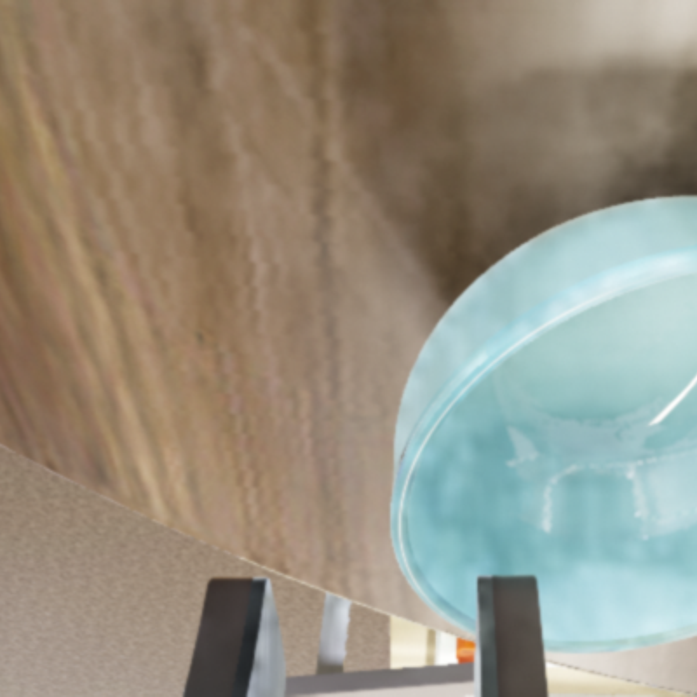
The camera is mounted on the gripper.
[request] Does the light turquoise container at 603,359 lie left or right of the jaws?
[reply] right
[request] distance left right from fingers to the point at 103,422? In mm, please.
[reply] left by 56
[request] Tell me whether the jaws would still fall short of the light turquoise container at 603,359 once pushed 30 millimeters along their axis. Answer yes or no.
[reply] yes
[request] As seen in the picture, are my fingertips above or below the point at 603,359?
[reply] below
